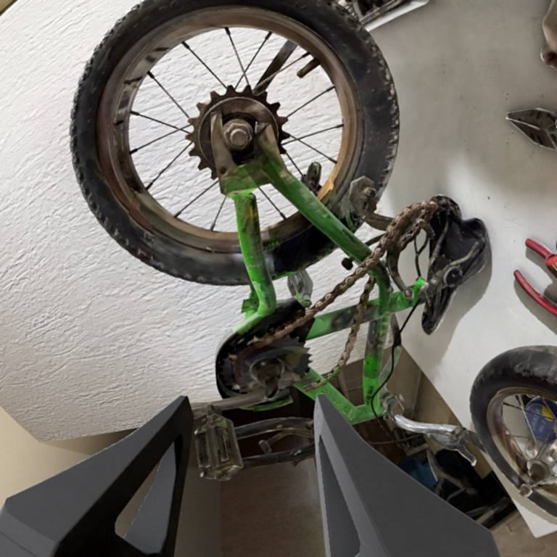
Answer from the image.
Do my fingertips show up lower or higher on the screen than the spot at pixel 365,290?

lower

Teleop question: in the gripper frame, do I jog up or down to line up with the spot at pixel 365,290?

down

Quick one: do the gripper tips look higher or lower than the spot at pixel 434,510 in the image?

higher

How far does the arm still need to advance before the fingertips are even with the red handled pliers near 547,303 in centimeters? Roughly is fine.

10

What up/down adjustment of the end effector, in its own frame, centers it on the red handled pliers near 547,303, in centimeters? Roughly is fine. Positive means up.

-2

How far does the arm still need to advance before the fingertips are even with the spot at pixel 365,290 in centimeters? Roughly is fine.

22

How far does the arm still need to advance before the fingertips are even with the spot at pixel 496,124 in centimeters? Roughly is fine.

17

